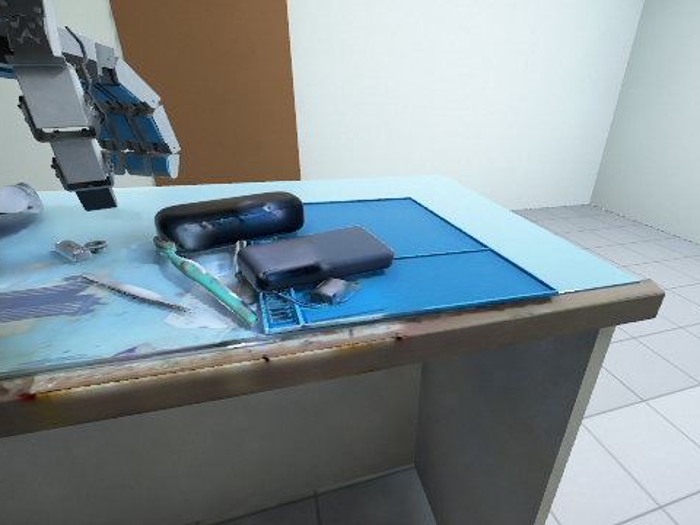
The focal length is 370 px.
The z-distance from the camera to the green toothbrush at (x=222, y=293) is twelve inches.
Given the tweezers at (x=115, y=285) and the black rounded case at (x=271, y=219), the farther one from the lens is the black rounded case.
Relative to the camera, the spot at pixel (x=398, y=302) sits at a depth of twelve inches.
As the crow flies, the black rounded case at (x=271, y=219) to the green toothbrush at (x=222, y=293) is five inches.
